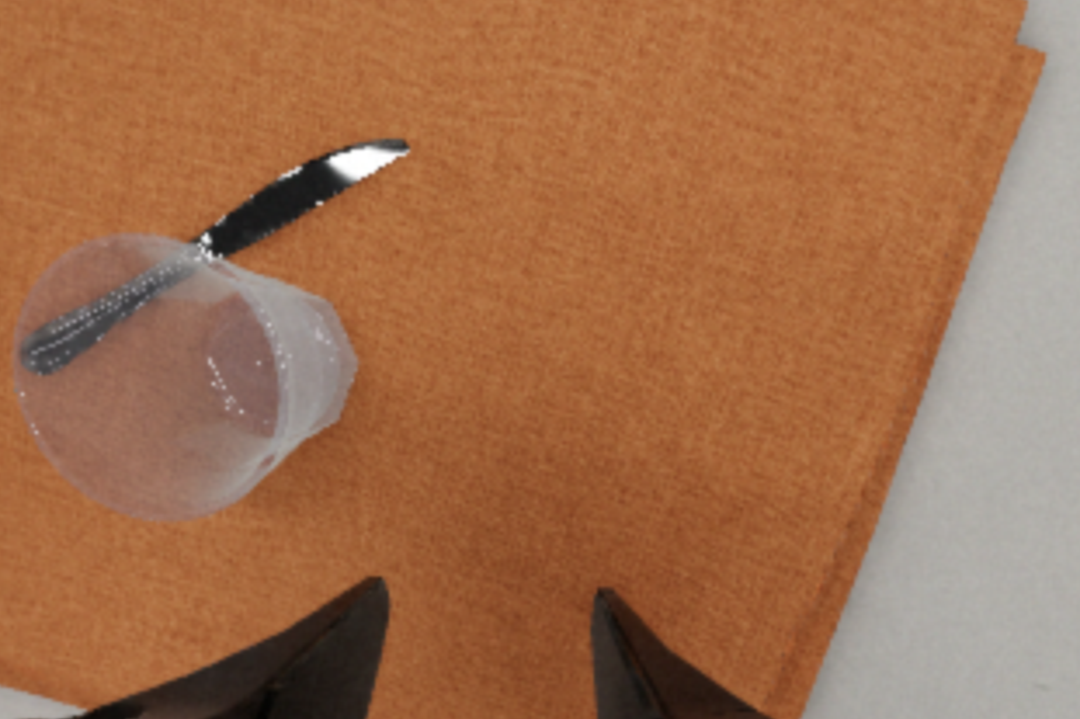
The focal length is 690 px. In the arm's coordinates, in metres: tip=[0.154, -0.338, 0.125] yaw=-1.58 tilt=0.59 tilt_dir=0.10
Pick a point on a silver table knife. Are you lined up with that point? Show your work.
Silver table knife: at (258, 213)
Where the gripper would land: (537, 435)
Offset right in the picture ≈ -0.115 m
Offset up in the picture ≈ 0.083 m
Picture right, in the arm's axes = (cos(yaw), sin(yaw)) = (cos(-1.58), sin(-1.58)) = (-0.009, -1.000)
Picture up, in the arm's axes = (-sin(yaw), cos(yaw)) = (1.000, -0.009)
Move = offset right * picture right + offset up * picture up = -0.115 * (-0.009, -1.000) + 0.083 * (1.000, -0.009) = (0.084, 0.114) m
Goal = tip + move = (0.154, -0.338) + (0.084, 0.114) = (0.238, -0.224) m
Distance to move = sqrt(0.084^2 + 0.114^2) = 0.142 m
Lined up (within 0.02 m)? 0.142 >= 0.02, so no
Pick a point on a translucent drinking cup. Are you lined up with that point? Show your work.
Translucent drinking cup: at (144, 349)
Where the gripper would land: (537, 435)
Offset right in the picture ≈ -0.140 m
Offset up in the picture ≈ 0.031 m
Picture right, in the arm's axes = (cos(yaw), sin(yaw)) = (cos(-1.58), sin(-1.58)) = (-0.009, -1.000)
Picture up, in the arm's axes = (-sin(yaw), cos(yaw)) = (1.000, -0.009)
Move = offset right * picture right + offset up * picture up = -0.140 * (-0.009, -1.000) + 0.031 * (1.000, -0.009) = (0.032, 0.140) m
Goal = tip + move = (0.154, -0.338) + (0.032, 0.140) = (0.186, -0.198) m
Distance to move = sqrt(0.032^2 + 0.140^2) = 0.144 m
Lined up (within 0.02 m)? 0.144 >= 0.02, so no
